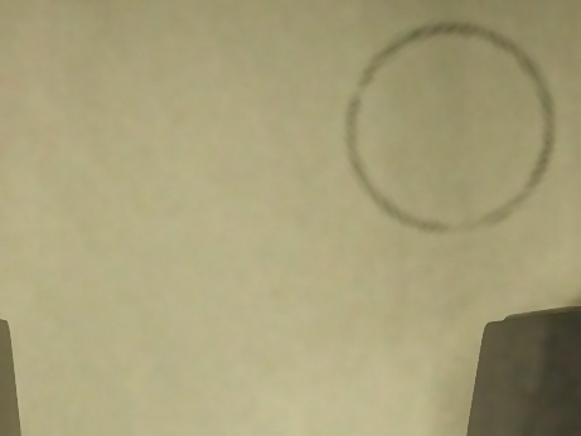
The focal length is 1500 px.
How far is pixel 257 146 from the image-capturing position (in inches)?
6.72

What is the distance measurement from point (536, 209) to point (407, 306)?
18 mm

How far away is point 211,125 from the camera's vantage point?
0.170 metres

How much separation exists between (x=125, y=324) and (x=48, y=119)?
0.082 ft

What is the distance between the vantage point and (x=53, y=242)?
0.559 feet

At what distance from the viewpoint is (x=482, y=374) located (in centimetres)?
10.1

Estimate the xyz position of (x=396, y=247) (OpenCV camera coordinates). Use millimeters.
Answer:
(12, 3, 173)

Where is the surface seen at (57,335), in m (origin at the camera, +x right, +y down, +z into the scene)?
(-0.027, 0.014, 0.171)

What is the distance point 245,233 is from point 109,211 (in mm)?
16

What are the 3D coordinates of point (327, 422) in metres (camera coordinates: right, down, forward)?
(0.004, 0.024, 0.174)

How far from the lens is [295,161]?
171mm

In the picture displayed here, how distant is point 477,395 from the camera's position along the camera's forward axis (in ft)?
0.337

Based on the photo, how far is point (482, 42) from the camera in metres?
0.171

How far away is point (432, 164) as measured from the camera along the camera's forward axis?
0.564 feet

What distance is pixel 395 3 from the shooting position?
6.70 inches
